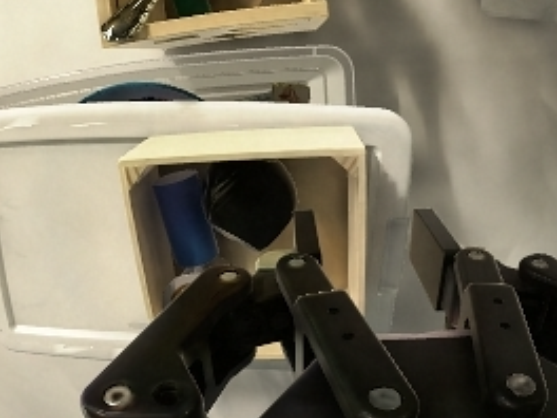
Prompt: From the camera, how far is the metal utensil seen at x=121, y=30? Roughly is fine. Write numbers in words.
Response: twenty-five centimetres

Prompt: Ranking the spot at x=473, y=123 and the spot at x=309, y=197 by distance from the camera, which comes out farther?
Response: the spot at x=473, y=123

Prompt: how far away is the spot at x=30, y=311 from the camera in this shot
Roughly is fine. Write numbers in words.
Response: thirty-four centimetres

Prompt: Is the spot at x=539, y=136 nearer the camera than the spot at x=95, y=167, or is it the reverse?
Response: the spot at x=95, y=167

Prompt: Which of the blue cylinder seen at x=182, y=203 and the spot at x=536, y=412 is at the front, depth-wise?
Response: the spot at x=536, y=412

Prompt: What's the distance to the spot at x=313, y=203 from the camera position? Roughly is fine. Write numbers in words.
Response: thirty centimetres

